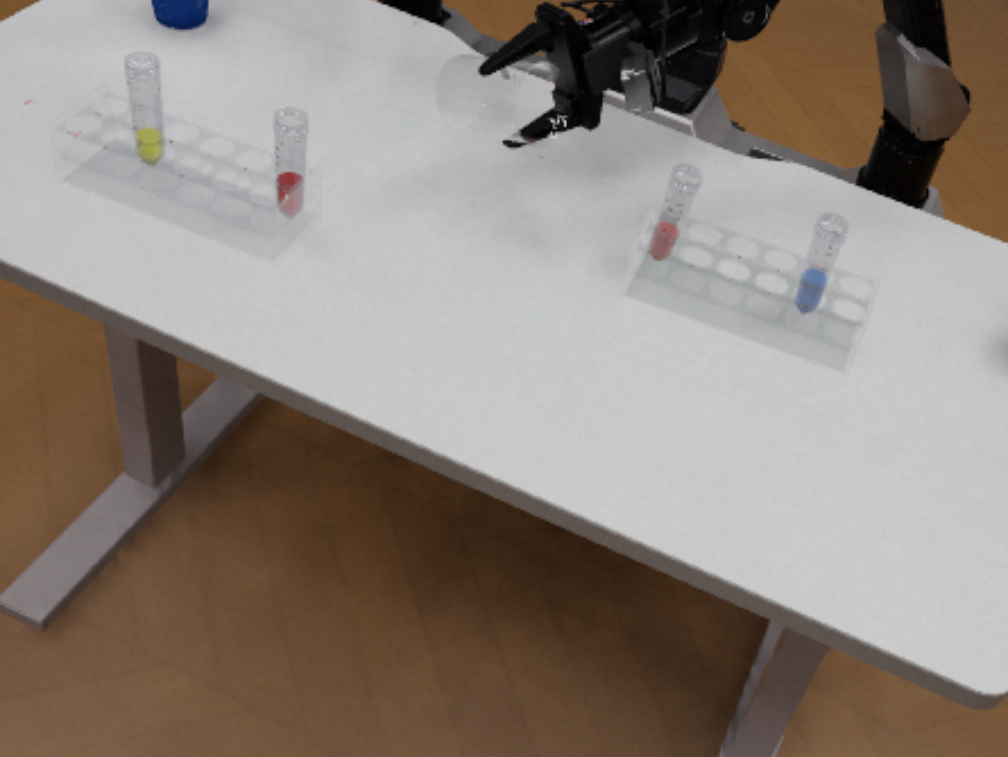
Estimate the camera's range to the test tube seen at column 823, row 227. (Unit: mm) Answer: About 1106 mm
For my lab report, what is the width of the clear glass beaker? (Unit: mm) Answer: About 62 mm
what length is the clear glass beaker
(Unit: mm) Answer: About 123 mm
